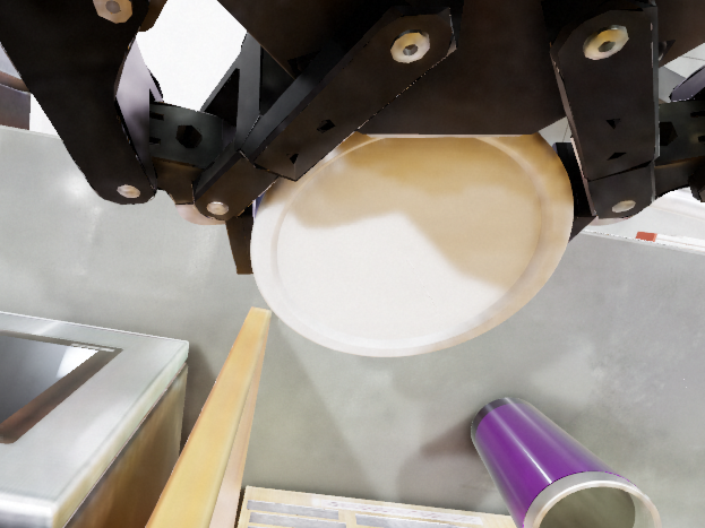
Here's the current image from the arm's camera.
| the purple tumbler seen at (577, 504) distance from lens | 0.401 m |
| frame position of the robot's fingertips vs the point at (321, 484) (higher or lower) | higher |
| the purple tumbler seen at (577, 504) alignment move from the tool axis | right: 0.201 m, then down: 0.084 m |
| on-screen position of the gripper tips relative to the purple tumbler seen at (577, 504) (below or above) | above |
